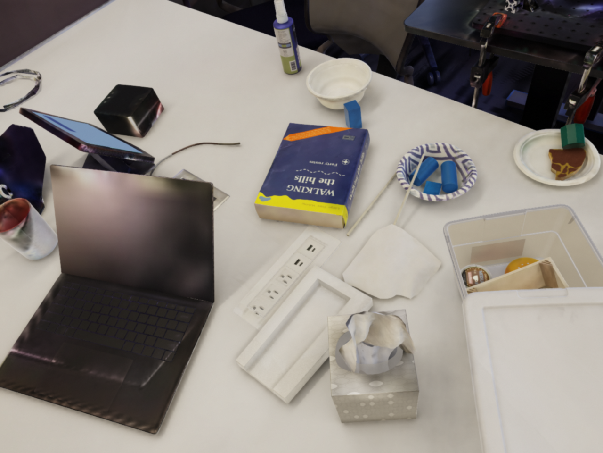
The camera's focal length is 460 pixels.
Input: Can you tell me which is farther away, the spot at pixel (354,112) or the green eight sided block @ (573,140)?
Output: the spot at pixel (354,112)
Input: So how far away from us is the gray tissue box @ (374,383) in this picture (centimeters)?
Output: The depth is 58.9cm.
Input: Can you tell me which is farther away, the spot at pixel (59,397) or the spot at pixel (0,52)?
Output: The spot at pixel (0,52) is farther.
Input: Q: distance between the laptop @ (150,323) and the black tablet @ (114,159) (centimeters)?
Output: ~42.3cm
